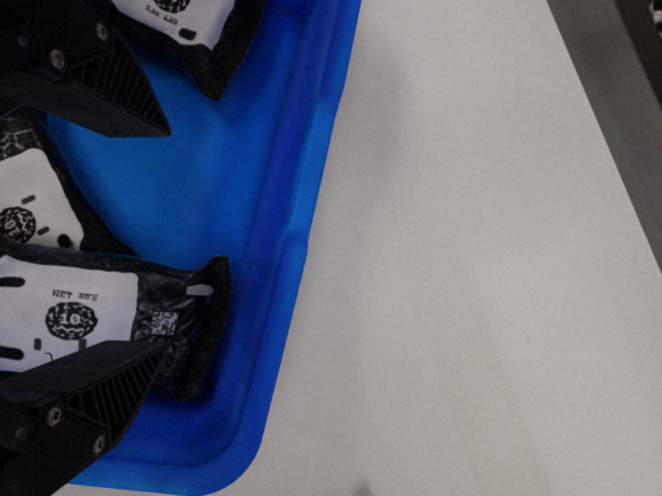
How far away does the spot at pixel (242,290) sit from the point where this was shot in inches? Approximately 10.6 inches.
Could you estimate how far the spot at pixel (193,170) is from the camera in inches? Approximately 11.4 inches.
How far back from the spot at pixel (511,464) is the spot at pixel (587,209) along the optical axis in inches? Approximately 2.0 inches.
How much distance separates the camera from the spot at pixel (425,177) in inches? Approximately 13.0 inches.
Estimate how far from the lens the spot at pixel (454,145) is. Give it in inches. Approximately 13.4 inches.
Camera-to-spot at pixel (391,298) range in inches? Approximately 12.2 inches.
